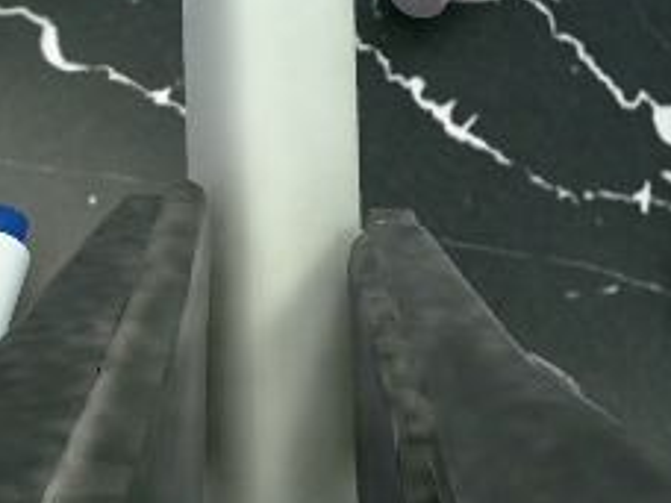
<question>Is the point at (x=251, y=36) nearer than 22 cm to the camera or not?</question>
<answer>Yes.</answer>
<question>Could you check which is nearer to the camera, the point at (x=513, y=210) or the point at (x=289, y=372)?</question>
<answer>point at (x=289, y=372)</answer>
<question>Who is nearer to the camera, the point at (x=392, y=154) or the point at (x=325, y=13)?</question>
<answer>point at (x=325, y=13)</answer>
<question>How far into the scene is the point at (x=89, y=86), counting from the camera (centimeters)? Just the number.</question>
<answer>28.8</answer>
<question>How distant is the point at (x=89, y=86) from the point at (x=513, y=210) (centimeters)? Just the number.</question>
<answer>6.6</answer>
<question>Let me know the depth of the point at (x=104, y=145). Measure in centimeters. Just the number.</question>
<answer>28.5</answer>
